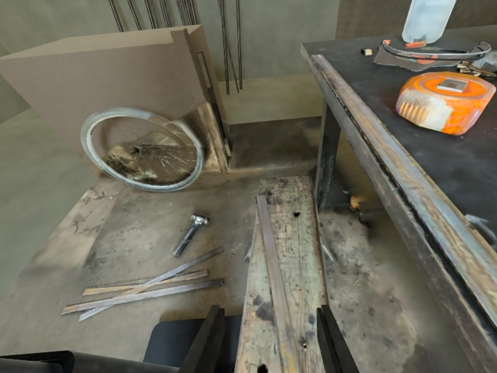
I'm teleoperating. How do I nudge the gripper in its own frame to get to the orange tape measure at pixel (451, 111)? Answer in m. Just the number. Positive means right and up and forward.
[0.191, 0.137, 0.107]
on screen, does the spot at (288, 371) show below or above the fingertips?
below
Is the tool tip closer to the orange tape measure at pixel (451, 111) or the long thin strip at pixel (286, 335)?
orange tape measure
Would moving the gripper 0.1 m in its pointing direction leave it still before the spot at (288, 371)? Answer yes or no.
yes
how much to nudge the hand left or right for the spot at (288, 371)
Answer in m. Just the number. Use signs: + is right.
0.025
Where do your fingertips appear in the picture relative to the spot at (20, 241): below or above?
below
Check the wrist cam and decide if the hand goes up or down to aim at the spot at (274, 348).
down
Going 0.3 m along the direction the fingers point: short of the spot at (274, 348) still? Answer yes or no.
no
